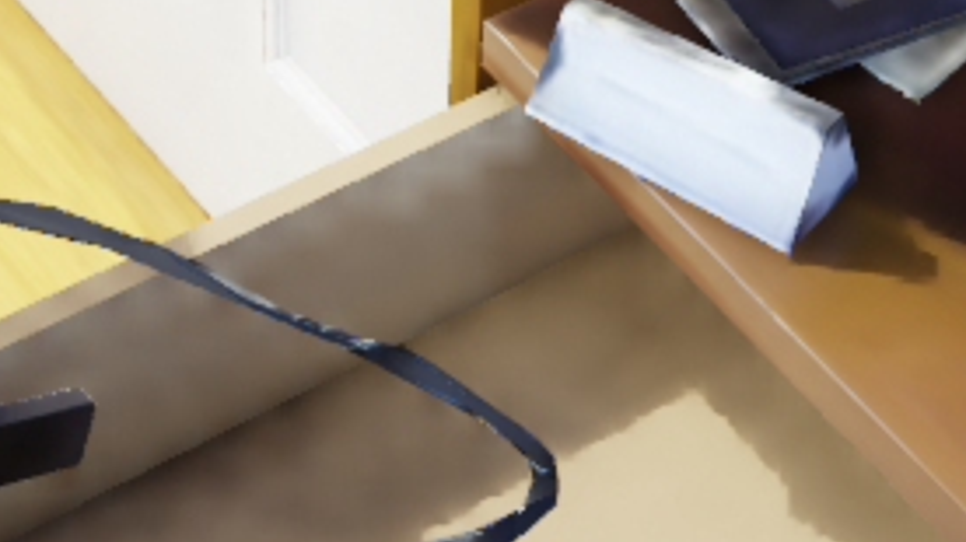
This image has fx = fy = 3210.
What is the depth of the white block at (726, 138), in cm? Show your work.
Physical size ≈ 9.5 cm
Opposite edges: (549, 50), (839, 195)
Size in pixels = sqrt((839 - 549)^2 + (195 - 50)^2) = 324 px
Distance = focal length * physical size / size in pixels = 3210 * 9.5 / 324 = 94.1 cm
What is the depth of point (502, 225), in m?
1.03
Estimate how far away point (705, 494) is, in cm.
101.4
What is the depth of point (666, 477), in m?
1.02
